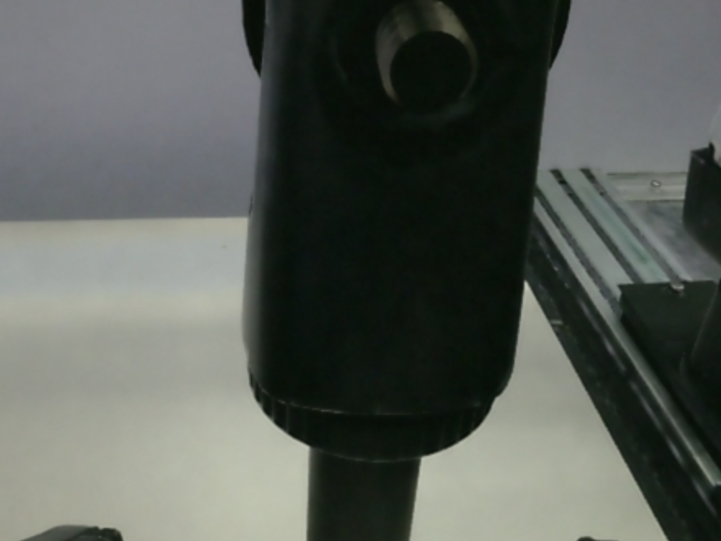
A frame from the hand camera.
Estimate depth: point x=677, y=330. 503 mm
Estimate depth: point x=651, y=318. 512 mm
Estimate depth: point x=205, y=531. 381 mm
